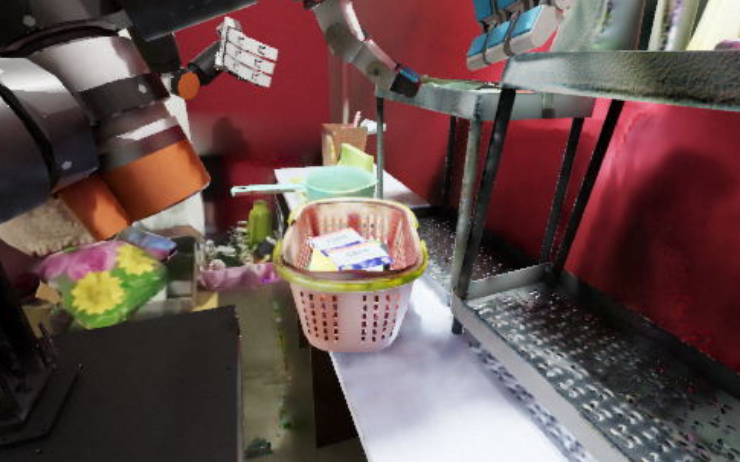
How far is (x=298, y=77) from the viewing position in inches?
77.98

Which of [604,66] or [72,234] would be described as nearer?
[604,66]

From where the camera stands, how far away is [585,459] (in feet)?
1.180

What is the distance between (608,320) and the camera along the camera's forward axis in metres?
0.494

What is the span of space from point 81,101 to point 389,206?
467 mm

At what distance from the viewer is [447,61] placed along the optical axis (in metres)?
0.885

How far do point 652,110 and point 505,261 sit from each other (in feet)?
1.124

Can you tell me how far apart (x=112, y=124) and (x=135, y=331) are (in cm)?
95.9

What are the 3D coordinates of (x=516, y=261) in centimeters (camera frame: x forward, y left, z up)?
(70.3, -28.4, -6.0)

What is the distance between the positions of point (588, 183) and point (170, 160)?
0.505m

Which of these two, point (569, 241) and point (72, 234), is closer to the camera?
point (569, 241)

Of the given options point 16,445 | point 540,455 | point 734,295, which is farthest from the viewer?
point 16,445

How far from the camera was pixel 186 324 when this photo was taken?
1.007 meters

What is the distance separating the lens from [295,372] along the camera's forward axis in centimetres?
134.4

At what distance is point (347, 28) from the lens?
0.318m

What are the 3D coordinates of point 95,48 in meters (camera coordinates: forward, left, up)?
(0.203, 0.154, 0.103)

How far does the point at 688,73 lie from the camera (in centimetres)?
23.2

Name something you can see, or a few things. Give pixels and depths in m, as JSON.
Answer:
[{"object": "black rack", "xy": [629, 75], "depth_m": 0.264}, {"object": "pink basket", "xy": [347, 340], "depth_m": 0.464}, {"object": "teal water dipper", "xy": [354, 177], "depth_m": 0.801}]
